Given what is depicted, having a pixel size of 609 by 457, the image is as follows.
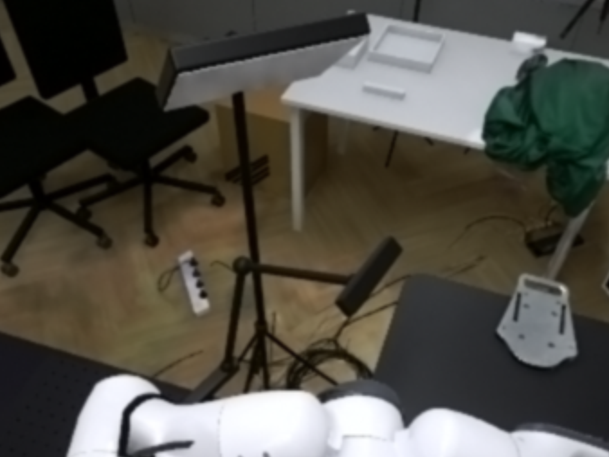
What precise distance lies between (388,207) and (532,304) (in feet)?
4.741

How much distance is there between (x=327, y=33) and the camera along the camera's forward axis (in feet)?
3.151

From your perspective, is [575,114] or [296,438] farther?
[575,114]

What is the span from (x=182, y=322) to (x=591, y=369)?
1556 millimetres

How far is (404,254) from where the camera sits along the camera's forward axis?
259.5 centimetres

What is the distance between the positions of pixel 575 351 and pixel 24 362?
1280 millimetres

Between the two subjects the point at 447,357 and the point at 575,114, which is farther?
the point at 575,114

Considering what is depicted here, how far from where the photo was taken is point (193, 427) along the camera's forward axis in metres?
0.648

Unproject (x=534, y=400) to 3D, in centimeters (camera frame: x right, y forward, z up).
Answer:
(51.9, 124.5, -39.0)

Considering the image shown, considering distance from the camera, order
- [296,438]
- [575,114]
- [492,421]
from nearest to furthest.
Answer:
[296,438] → [492,421] → [575,114]

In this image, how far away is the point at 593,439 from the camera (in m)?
0.730

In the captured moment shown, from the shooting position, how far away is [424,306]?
4.719 ft

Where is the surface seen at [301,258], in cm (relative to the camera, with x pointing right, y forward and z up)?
(-0.9, 258.1, -14.0)

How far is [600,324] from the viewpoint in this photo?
1.394 metres

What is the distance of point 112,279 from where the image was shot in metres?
2.494

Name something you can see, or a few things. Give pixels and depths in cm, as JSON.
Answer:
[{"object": "black stand", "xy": [318, 38], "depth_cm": 95.5}, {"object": "metal mounting plate", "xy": [521, 342], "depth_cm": 133.5}, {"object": "white tray", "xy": [388, 45], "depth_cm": 246.5}, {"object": "green cloth", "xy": [575, 128], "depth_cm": 184.9}]

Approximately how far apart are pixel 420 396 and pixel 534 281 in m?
0.474

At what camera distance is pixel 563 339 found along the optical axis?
1.341 meters
